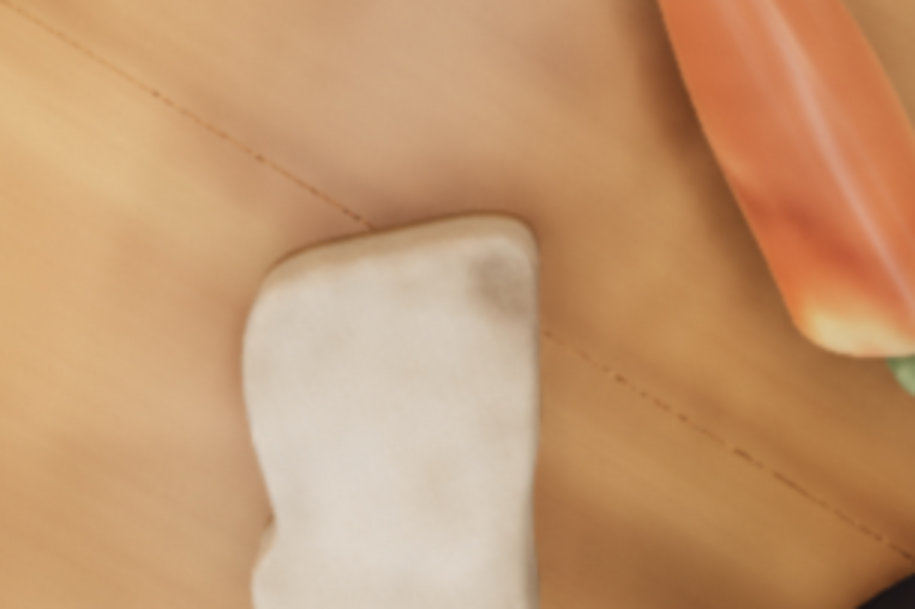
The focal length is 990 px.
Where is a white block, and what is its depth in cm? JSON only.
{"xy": [415, 592], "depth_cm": 22.5}
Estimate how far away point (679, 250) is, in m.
0.24
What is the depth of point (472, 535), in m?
0.22
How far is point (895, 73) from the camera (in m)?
0.23
